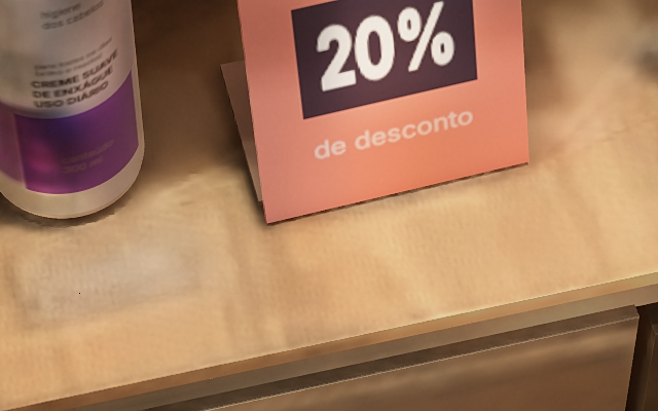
1. dist the surface at column 84, row 26 to the surface at column 95, row 204? Use cm. Just the number.
10.2
2. How far is the surface at column 328, row 198 from me, looking through this camera? Use cm. Just the number.
95.0
3. Calculate the distance from the surface at column 5, row 158 to the surface at column 323, row 8. Use cm. Just the number.
12.5
4. Determine whether the surface at column 5, row 158 is positioned at a distance of less than 150 cm from the camera.
Yes.
5. Compute the depth of the surface at column 95, row 204 in camera coordinates. Use cm. Just the number.
94.1
6. Depth reading at the surface at column 345, row 172? Use cm. Just the number.
94.5
7. What's the depth to the surface at column 323, row 8? Use cm. Just the number.
90.1
8. Less than 200 cm from the camera: is that where the surface at column 84, row 26 is?
Yes.
